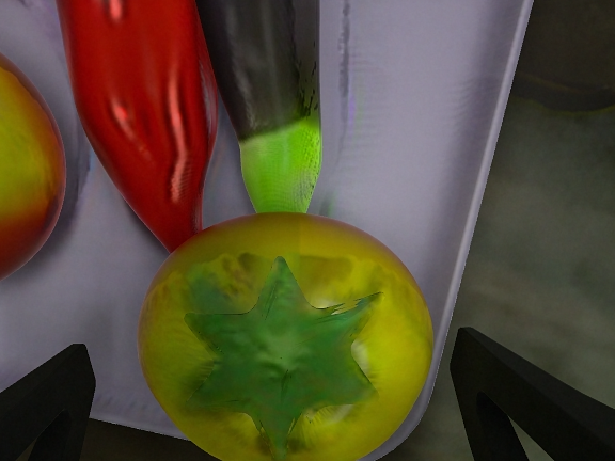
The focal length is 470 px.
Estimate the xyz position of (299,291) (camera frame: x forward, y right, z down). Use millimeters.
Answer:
(97, -2, 13)

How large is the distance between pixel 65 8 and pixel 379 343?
11.2 centimetres

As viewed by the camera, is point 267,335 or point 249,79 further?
point 249,79

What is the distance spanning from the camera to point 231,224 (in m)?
0.114

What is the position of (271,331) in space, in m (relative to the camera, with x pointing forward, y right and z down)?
(0.096, -0.007, 0.021)

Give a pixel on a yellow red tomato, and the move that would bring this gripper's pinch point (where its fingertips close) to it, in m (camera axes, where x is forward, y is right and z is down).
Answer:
(281, 322), offset (-0.018, 0.003, -0.011)

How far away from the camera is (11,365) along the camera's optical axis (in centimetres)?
14.7

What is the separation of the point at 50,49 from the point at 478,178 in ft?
0.453

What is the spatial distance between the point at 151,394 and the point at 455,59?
0.147 metres

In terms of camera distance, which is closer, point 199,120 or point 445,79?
point 199,120

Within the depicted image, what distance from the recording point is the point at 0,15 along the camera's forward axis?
0.459ft

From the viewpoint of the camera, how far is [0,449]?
0.075m

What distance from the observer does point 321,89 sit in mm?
149

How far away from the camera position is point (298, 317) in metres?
0.096

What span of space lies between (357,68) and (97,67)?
7.7 cm

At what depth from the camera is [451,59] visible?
151 mm

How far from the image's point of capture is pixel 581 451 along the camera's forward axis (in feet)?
0.235

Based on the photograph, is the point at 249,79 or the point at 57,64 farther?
the point at 57,64
